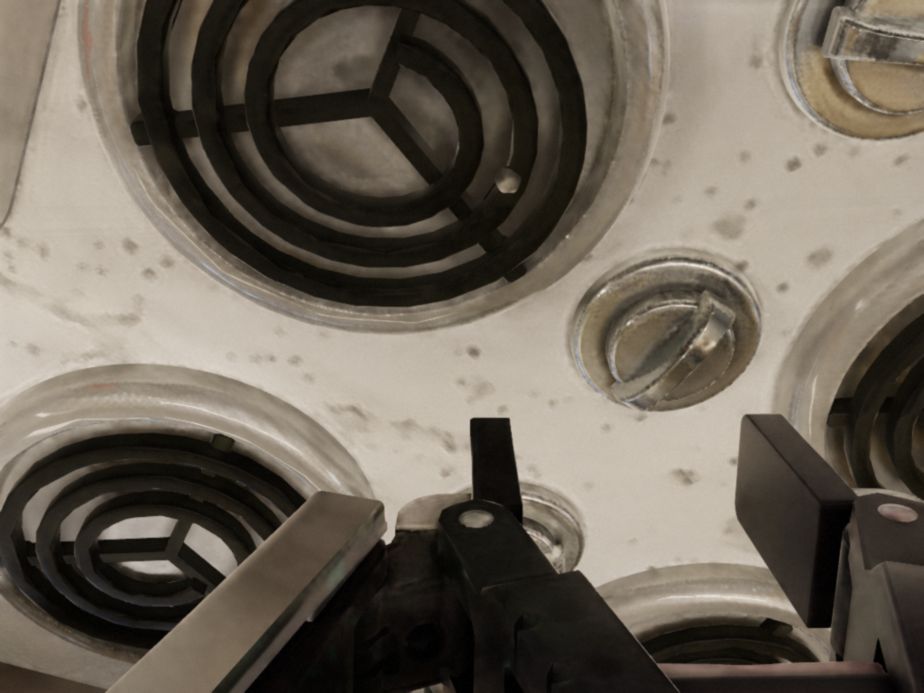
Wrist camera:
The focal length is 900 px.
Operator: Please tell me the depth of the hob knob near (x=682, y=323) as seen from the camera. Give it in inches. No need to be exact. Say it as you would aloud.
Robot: nine inches
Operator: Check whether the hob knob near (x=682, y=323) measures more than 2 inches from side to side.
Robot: no
